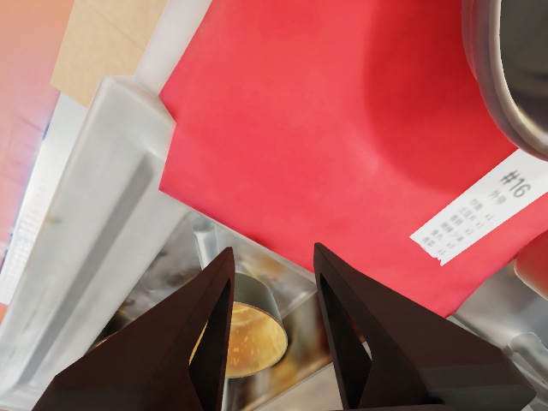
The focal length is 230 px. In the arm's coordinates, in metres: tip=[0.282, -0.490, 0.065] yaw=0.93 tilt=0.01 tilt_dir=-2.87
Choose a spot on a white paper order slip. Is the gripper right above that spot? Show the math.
White paper order slip: at (521, 189)
Going straight down, the gripper lands at: (271, 192)
Gap right in the image ~ 0.206 m
Gap up in the image ~ -0.010 m
Image right, in the arm's axes = (cos(yaw), sin(yaw)) = (cos(0.93), sin(0.93)) = (0.598, 0.802)
Image up, in the arm's axes = (-sin(yaw), cos(yaw)) = (-0.802, 0.598)
Move = gap right * image right + gap up * image up = 0.206 * (0.598, 0.802) + (-0.010) * (-0.802, 0.598) = (0.131, 0.159) m
Target = tip + move = (0.282, -0.490) + (0.131, 0.159) = (0.413, -0.331) m
Length of the move = sqrt(0.131**2 + 0.159**2) = 0.206 m
Lined up (within 0.02 m)? 0.206 >= 0.02, so no
